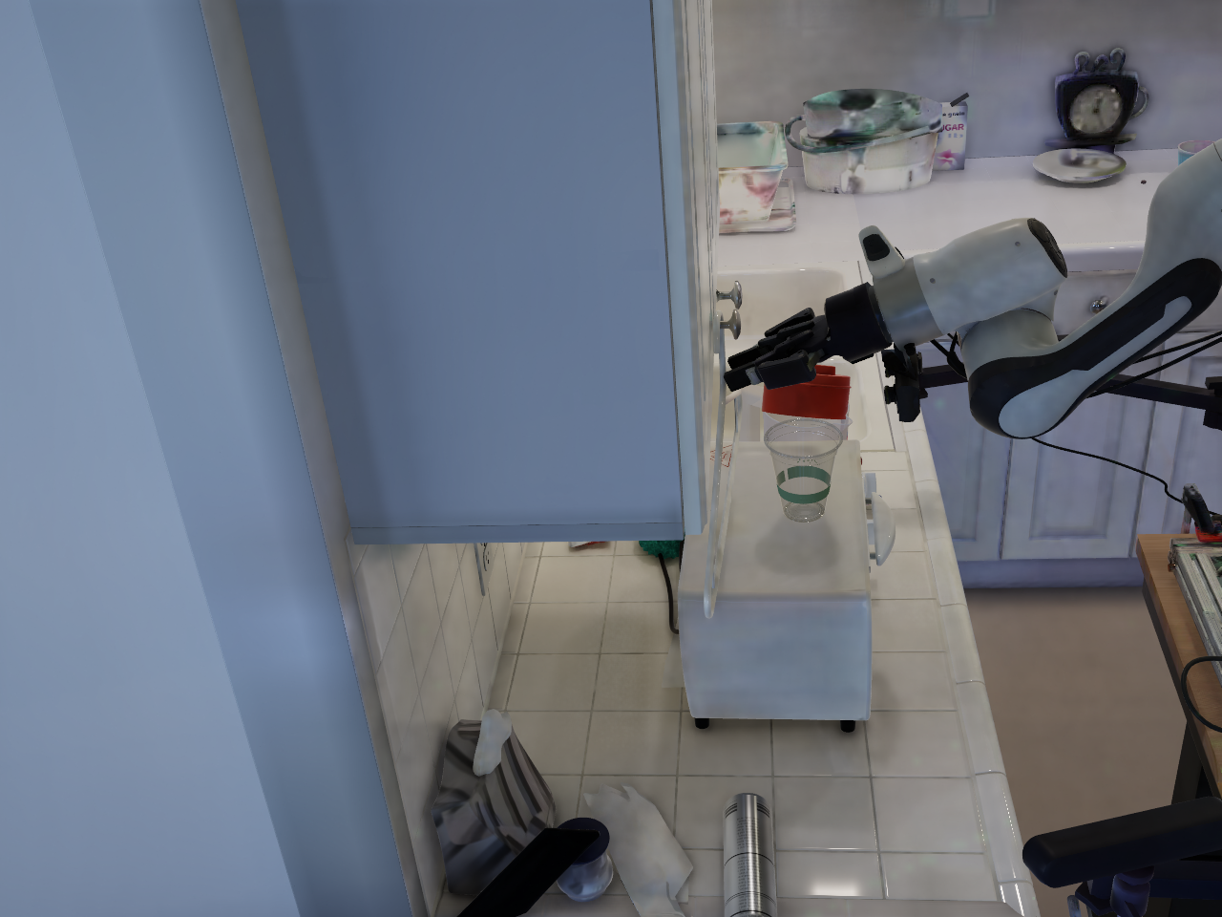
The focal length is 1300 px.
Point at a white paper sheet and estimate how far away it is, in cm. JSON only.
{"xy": [637, 860], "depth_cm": 137.8}
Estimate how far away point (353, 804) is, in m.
1.224
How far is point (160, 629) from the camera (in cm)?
116.3
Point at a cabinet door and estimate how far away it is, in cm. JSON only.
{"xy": [691, 216], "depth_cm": 96.1}
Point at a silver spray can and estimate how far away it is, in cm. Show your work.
Pixel: (747, 867)
Edge pixels: (723, 856), (774, 854)
Span in pixels = sqrt((774 - 723)^2 + (856 - 854)^2) = 51 px
Actual span: about 5.3 cm
Distance from the camera = focal length * actual span / span in pixels = 1300 * 5.3 / 51 = 135.1 cm
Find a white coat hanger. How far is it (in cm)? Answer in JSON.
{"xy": [710, 588], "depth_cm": 129.8}
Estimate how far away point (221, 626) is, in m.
1.124
